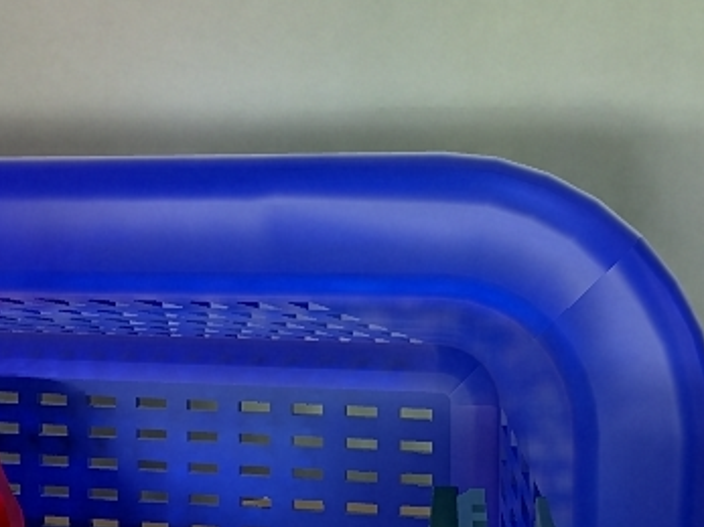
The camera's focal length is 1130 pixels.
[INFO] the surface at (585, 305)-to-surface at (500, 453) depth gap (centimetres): 10.2
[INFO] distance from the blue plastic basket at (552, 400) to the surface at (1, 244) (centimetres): 7.4
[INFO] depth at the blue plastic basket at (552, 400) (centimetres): 14.9
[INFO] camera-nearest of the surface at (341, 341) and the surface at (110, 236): surface at (110, 236)
